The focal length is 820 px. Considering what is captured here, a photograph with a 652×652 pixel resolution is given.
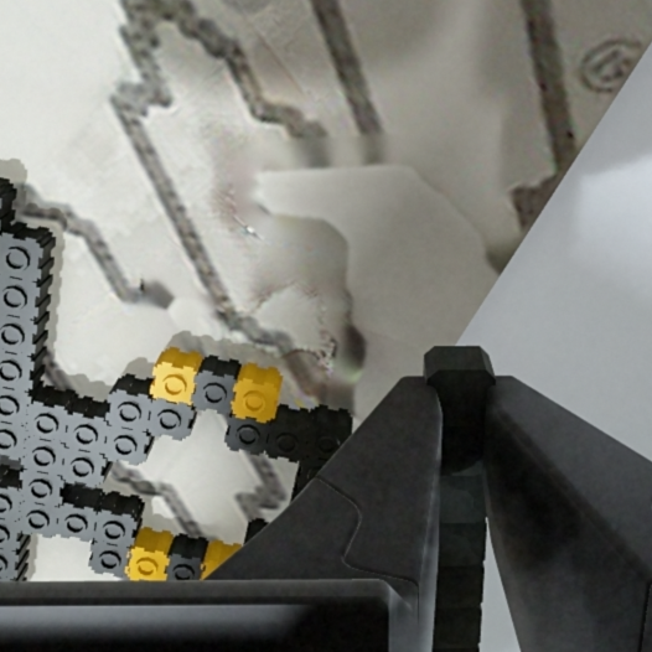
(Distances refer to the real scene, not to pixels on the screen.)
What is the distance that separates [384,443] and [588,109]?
0.078 m

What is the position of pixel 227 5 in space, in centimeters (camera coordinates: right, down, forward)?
(-1.6, -5.1, 12.9)

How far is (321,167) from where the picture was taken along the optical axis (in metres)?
0.139

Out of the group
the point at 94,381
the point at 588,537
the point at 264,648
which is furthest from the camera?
the point at 94,381

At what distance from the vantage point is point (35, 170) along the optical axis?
0.465ft

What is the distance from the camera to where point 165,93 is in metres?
0.135

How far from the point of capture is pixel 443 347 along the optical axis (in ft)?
0.345

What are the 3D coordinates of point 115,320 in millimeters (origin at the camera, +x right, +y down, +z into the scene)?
(-38, -1, 153)

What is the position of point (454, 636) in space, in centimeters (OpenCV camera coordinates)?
(1.8, 4.3, 11.7)

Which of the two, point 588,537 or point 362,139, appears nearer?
point 588,537

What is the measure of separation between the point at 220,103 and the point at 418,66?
0.109ft

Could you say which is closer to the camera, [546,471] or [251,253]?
[546,471]

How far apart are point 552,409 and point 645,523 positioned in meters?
0.028

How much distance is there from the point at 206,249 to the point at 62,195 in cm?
2.6

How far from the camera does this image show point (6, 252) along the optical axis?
140 mm

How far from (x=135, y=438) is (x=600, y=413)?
3.50 inches

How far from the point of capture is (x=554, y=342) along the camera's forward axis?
0.154 m

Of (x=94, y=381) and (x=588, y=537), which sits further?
(x=94, y=381)

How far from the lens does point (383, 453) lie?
0.262 ft

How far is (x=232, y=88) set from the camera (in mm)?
134

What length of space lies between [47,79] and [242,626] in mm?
121

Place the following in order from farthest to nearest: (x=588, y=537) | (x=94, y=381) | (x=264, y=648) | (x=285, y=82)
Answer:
(x=94, y=381)
(x=285, y=82)
(x=588, y=537)
(x=264, y=648)

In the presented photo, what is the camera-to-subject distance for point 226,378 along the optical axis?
0.149 metres
